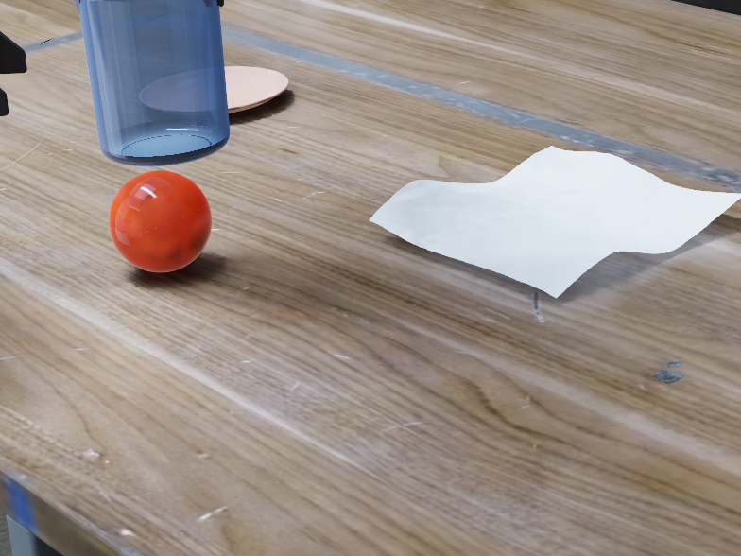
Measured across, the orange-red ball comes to 54 mm.
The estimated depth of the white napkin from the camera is 1107 mm.
